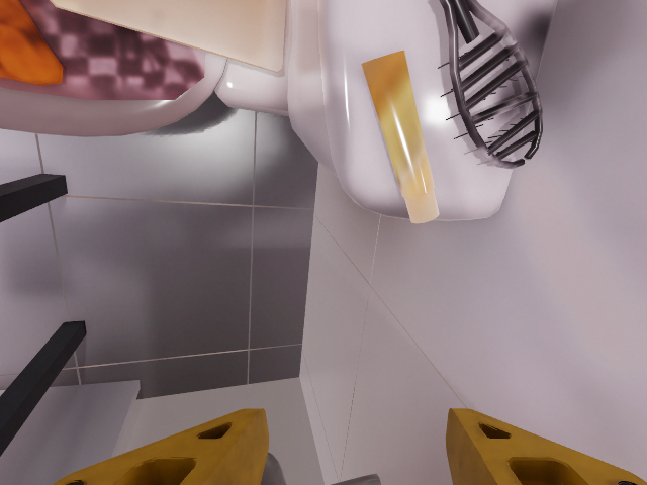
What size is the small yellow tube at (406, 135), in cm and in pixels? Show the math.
True size ≈ 10.5 cm
Edge pixels: (382, 56), (432, 219)
Apparent size = √((432 − 382)² + (219 − 56)²) = 170 px
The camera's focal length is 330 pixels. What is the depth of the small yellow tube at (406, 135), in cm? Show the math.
Distance = focal length × true size / apparent size = 330 × 10.5 / 170 = 20.4 cm
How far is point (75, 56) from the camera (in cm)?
39.7
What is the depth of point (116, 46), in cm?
40.7
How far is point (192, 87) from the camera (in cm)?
45.3
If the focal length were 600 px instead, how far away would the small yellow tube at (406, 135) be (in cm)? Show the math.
Distance = focal length × true size / apparent size = 600 × 10.5 / 170 = 37.1 cm
